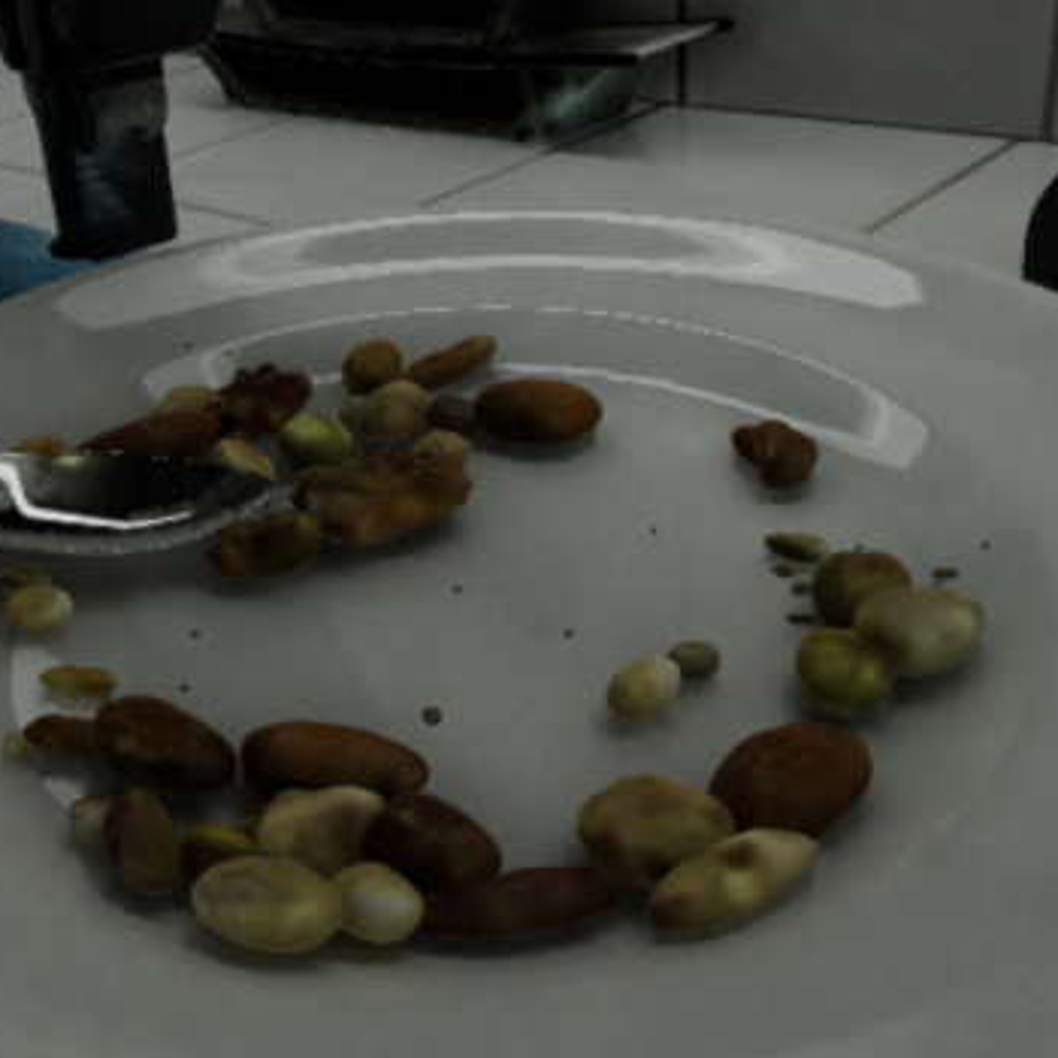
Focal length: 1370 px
> Quick check: the peanut seen at (950, 627) wider than 3 cm? Yes or no?
No.
> Give me the direct distance from the tan nut seen at (642, 832) to the silver spoon seen at (7, 509).
About 11.0 cm apart.
> Depth reading at the almond seen at (421, 853)?
It's roughly 13.7 cm from the lens.
> At what distance from the camera does the tan nut seen at (642, 832) appear?
13.5 cm, roughly.
> I'd like the distance from the camera to the peanut seen at (950, 627).
The depth is 15.6 cm.
